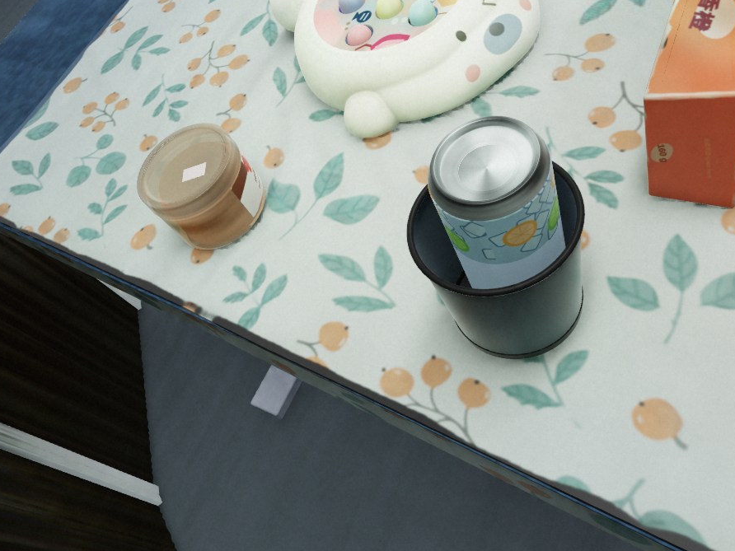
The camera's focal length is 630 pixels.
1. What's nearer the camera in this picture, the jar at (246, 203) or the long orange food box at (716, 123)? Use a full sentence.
Of the jar at (246, 203) and the long orange food box at (716, 123), nearest the camera position is the long orange food box.
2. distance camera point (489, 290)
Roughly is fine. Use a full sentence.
Measured from the camera, point (489, 290) is 31cm away.
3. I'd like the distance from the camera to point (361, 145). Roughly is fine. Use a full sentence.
Point (361, 145) has a depth from the camera of 53cm.
